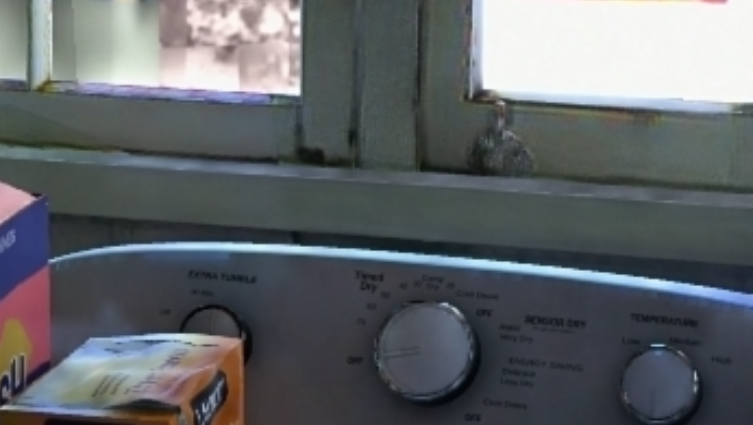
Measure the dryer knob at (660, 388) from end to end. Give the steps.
Physical span ≈ 5.4 cm
Endpoints: (629, 357), (691, 420)
Span in the image = sqrt((691 - 629)^2 + (420 - 357)^2) = 88 px
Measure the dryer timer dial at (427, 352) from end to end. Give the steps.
Physical span ≈ 7.0 cm
Endpoints: (389, 315), (465, 390)
Span in the image = sqrt((465 - 389)^2 + (390 - 315)^2) = 107 px
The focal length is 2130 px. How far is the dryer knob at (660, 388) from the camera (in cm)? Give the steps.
Depth = focal length * physical span / span in the image = 2130 * 5.4 / 88 = 130.7 cm
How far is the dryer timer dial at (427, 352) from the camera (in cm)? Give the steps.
Depth = focal length * physical span / span in the image = 2130 * 7.0 / 107 = 139.3 cm
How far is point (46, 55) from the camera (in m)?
1.819
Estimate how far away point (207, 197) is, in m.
1.730
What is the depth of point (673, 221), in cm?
159.6
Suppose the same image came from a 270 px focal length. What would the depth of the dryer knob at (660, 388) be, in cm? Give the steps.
Depth = focal length * physical span / span in the image = 270 * 5.4 / 88 = 16.6 cm
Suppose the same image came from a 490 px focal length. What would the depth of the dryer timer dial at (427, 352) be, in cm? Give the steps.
Depth = focal length * physical span / span in the image = 490 * 7.0 / 107 = 32.1 cm
